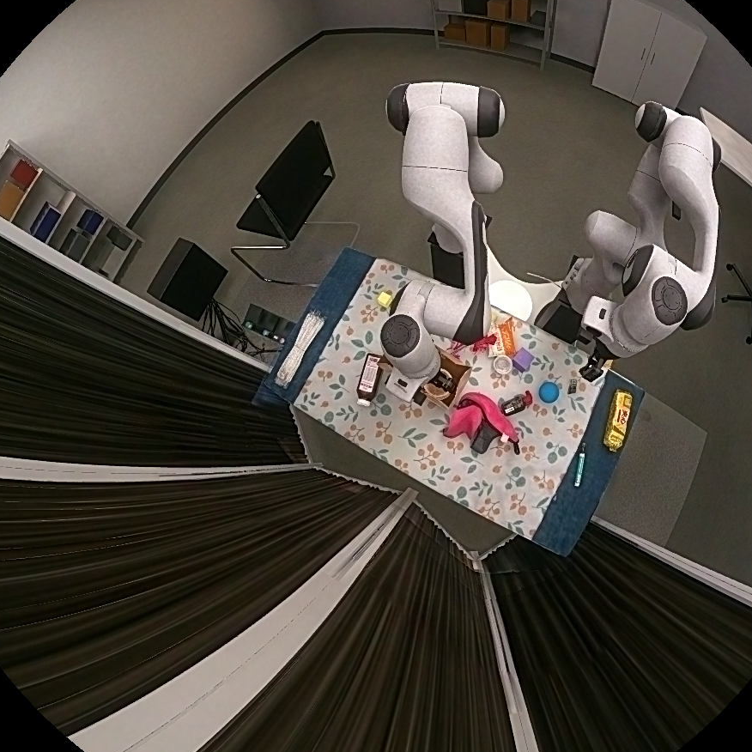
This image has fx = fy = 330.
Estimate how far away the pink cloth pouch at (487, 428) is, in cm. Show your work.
Actual size ≈ 14.3 cm
Opposite edges: (476, 452), (498, 407)
Size in pixels = √((498 - 476)² + (452 - 407)²) = 50 px
Distance = focal length × actual size / size in pixels = 330 × 14.3 / 50 = 94.4 cm
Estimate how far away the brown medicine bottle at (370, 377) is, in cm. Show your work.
Actual size ≈ 14.5 cm
Opposite edges: (364, 399), (377, 354)
Size in pixels = √((377 - 364)² + (399 - 354)²) = 47 px
Distance = focal length × actual size / size in pixels = 330 × 14.5 / 47 = 101.8 cm
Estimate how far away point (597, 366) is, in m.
0.554
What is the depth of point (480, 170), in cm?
69.5
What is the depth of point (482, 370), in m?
0.989
